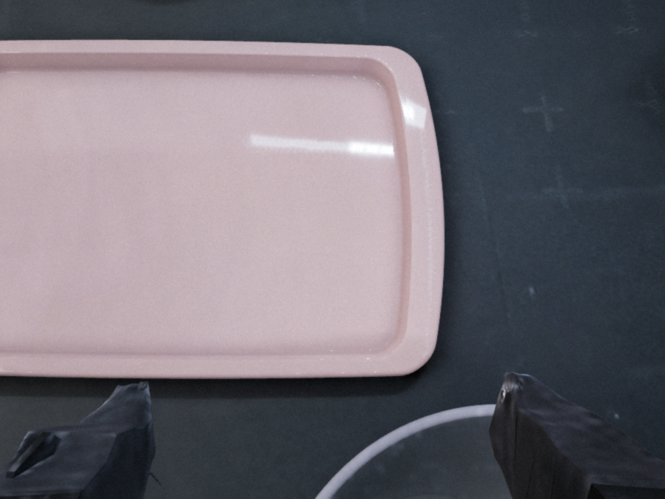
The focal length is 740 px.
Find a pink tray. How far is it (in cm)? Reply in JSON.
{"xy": [250, 210], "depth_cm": 31.9}
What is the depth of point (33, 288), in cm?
30.6
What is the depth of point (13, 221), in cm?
31.6
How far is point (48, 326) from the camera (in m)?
0.301
